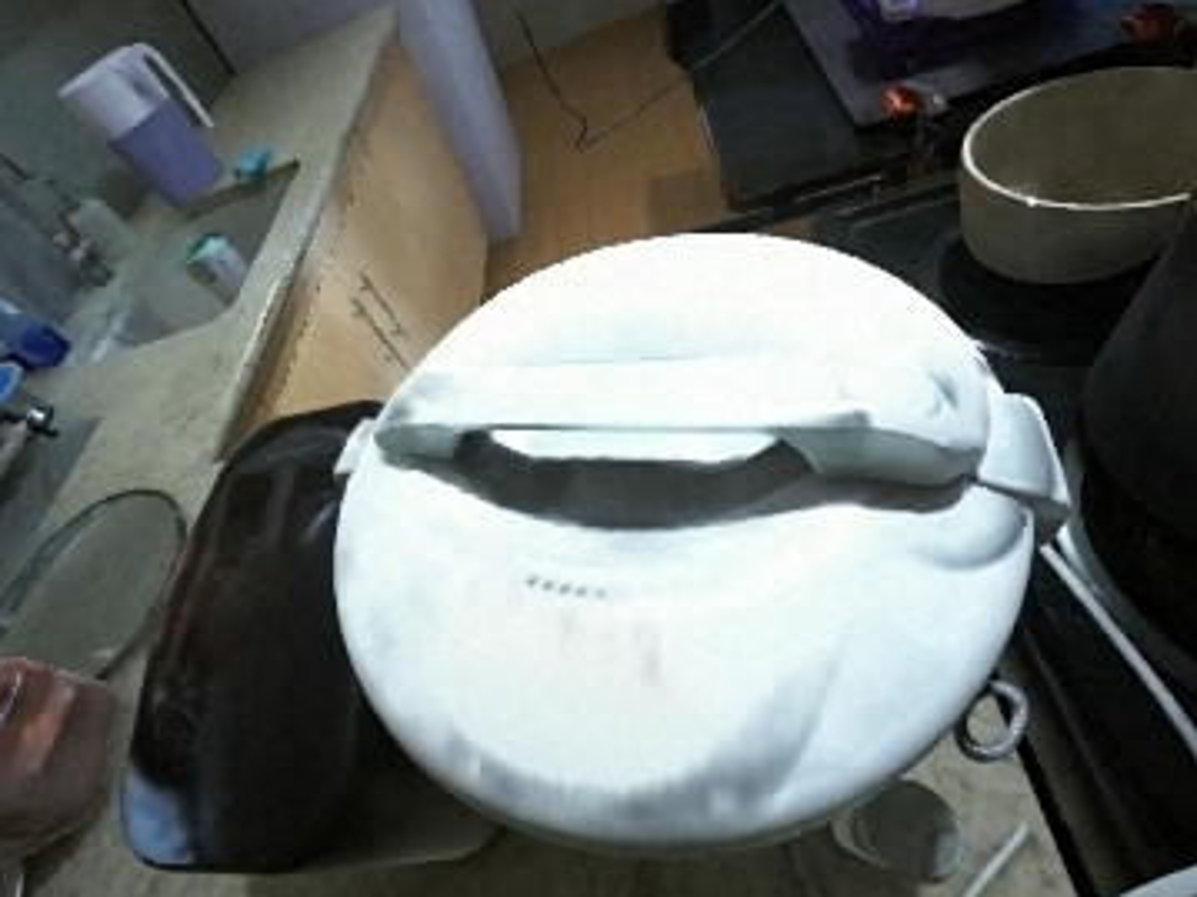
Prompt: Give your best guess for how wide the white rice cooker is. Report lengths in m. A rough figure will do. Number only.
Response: 0.23

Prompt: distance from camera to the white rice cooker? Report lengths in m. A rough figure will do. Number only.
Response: 0.15

